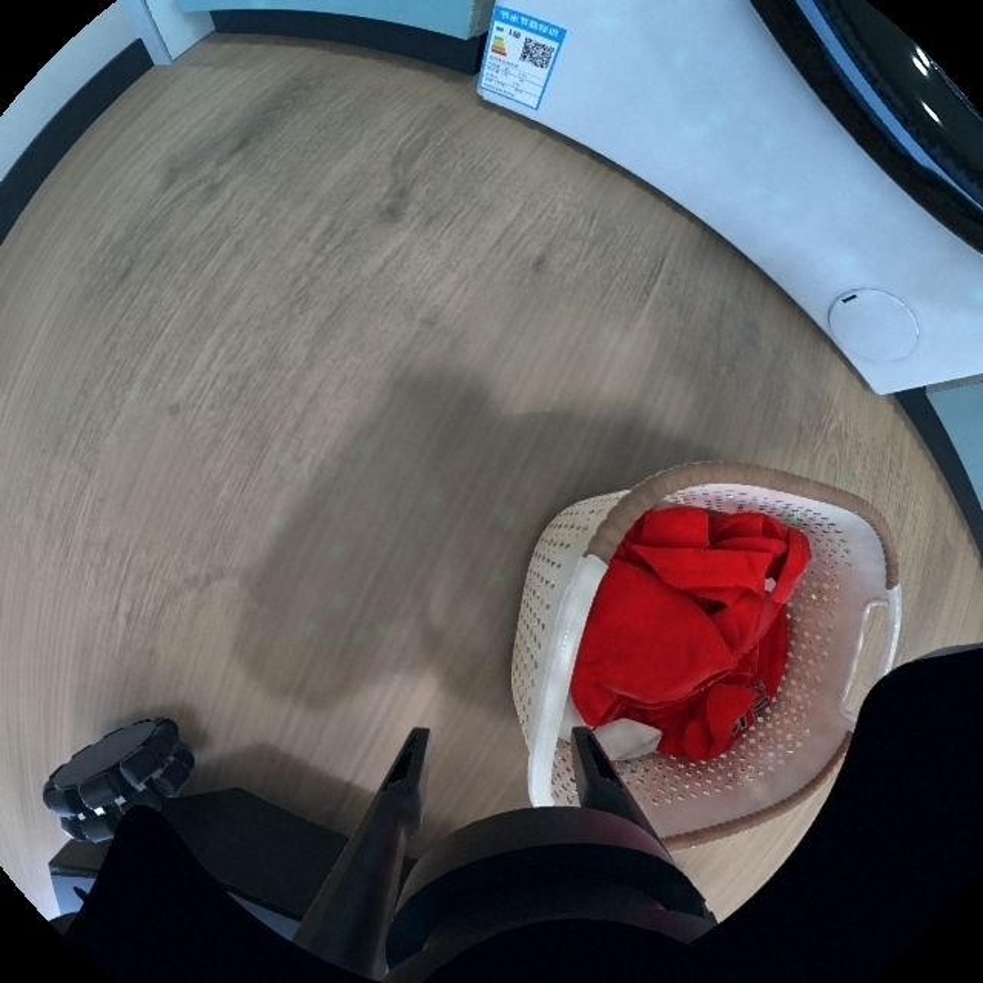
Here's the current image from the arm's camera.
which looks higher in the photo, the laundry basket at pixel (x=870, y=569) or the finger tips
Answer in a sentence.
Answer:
In the photo, the laundry basket at pixel (x=870, y=569) appears higher than the finger tips.
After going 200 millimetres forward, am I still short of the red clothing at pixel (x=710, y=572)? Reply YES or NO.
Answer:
NO
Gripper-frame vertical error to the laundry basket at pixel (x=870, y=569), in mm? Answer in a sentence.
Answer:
The up/down move of the end effector in its own frame that lines it up with the laundry basket at pixel (x=870, y=569) is 18 millimetres down.
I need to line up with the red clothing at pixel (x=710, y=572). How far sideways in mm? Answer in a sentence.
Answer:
The lateral shift required before the jaws line up with the red clothing at pixel (x=710, y=572) is 143 millimetres right.
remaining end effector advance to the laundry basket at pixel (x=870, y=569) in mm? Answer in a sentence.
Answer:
Along the gripper's pointing direction, the laundry basket at pixel (x=870, y=569) lies ahead of the fingertips by 124 millimetres.
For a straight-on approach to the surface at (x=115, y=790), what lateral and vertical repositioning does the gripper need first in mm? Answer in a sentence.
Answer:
For the TCP to aim directly at the surface at (x=115, y=790), the required in-plane correction is 253 millimetres left and 134 millimetres down.
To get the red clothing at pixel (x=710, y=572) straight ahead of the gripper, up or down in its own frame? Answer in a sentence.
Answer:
For pointing at the red clothing at pixel (x=710, y=572), the required vertical shift in the gripper's own frame is down.
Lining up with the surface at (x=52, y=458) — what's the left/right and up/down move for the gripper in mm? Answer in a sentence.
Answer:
In the wrist camera view, aligning the jaws with the surface at (x=52, y=458) takes a move of 413 millimetres left and 68 millimetres up.
